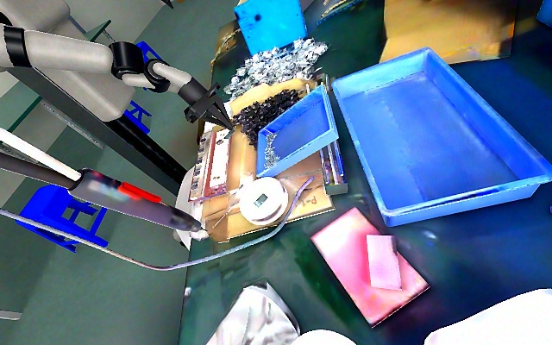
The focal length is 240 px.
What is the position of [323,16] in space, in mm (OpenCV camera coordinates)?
(192, -624, 971)

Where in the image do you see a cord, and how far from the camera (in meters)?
(2,212), 0.287 meters

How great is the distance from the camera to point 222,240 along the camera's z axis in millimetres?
538

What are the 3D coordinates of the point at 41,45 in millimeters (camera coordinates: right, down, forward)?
(-400, -217, 413)

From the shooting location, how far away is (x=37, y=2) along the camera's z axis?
25.27 inches

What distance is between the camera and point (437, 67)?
21.13 inches

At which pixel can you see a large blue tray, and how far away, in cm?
(420, 145), 49.4 cm

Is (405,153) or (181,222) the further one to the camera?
(405,153)

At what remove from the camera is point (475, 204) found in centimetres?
38.2

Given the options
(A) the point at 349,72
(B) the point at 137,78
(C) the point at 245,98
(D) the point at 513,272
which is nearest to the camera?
(D) the point at 513,272

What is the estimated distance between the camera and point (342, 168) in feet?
1.60

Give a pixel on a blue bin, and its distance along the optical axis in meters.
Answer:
[295, 143], 0.577 meters

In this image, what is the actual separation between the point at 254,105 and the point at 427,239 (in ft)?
1.93

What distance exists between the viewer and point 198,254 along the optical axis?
54.2 centimetres

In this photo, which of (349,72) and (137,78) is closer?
(137,78)

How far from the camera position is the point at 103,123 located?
3.025 ft

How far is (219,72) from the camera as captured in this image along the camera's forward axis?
3.462 feet

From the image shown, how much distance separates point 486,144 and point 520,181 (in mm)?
134

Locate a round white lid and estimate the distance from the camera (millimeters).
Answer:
(266, 185), 549 millimeters

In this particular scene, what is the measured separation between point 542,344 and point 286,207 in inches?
15.02

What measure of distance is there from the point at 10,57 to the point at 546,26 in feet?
3.53
